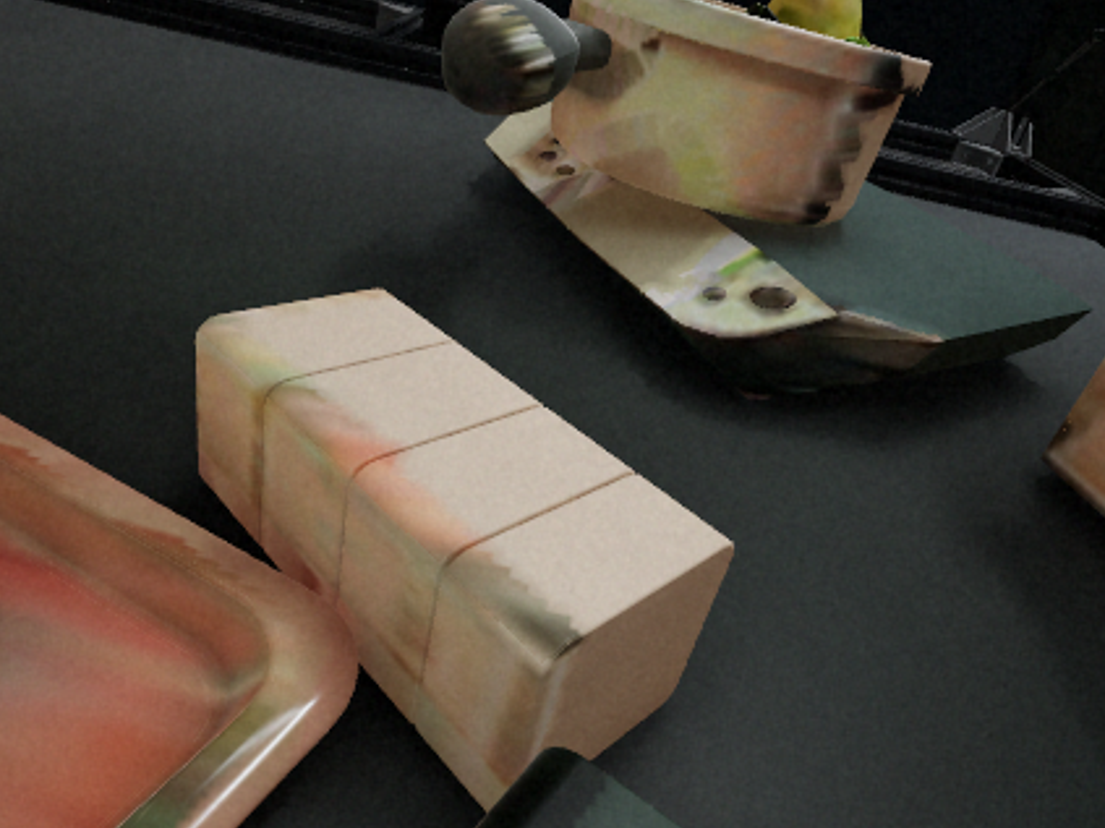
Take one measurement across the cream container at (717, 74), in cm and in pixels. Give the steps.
Real span ≈ 13.8 cm
Edge pixels: (446, 27), (877, 152)
Apparent span = √((877 - 446)² + (152 - 27)²) = 449 px
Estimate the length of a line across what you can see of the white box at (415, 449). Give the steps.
Real span ≈ 9.4 cm
Edge pixels: (290, 303), (643, 718)
Apparent span = √((643 - 290)² + (718 - 303)²) = 545 px
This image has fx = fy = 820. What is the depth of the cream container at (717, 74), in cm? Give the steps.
Distance = focal length × real span / apparent span = 820 × 13.8 / 449 = 25.2 cm
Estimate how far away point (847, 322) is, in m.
0.22
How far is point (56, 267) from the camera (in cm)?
22.1
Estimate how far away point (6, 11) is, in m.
0.45
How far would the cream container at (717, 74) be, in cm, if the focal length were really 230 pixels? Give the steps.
Distance = focal length × real span / apparent span = 230 × 13.8 / 449 = 7.1 cm
